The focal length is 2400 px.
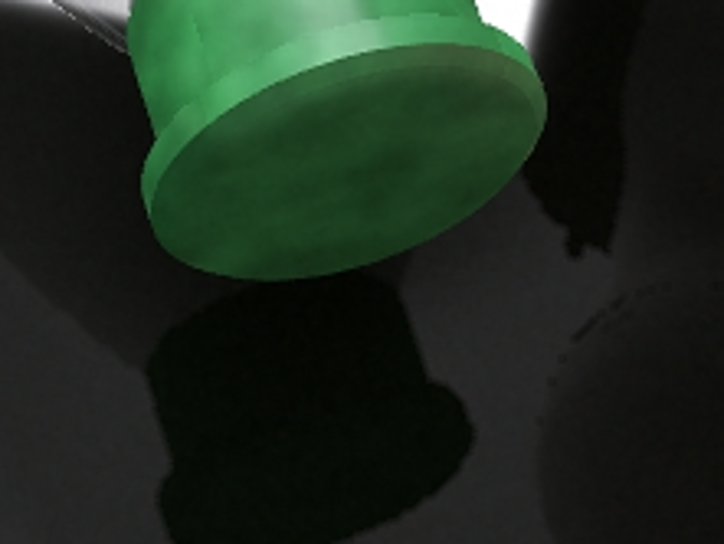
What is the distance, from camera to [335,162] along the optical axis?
0.172 metres

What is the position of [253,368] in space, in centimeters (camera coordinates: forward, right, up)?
(19.9, -0.9, -0.8)

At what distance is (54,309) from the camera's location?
0.658 feet

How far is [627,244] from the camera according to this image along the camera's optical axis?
206mm

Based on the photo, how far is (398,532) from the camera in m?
0.193

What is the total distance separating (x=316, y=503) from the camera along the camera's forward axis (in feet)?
0.634

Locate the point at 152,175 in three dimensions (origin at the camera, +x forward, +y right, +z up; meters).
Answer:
(0.169, -0.015, 0.007)

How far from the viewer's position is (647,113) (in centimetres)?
21.3

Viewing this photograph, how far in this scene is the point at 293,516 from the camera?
19.3 cm

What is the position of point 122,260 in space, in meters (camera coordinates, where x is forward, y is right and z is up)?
(0.203, -0.020, 0.001)

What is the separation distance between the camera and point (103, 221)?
0.672 feet

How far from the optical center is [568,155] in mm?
210

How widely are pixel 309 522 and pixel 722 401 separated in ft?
0.118
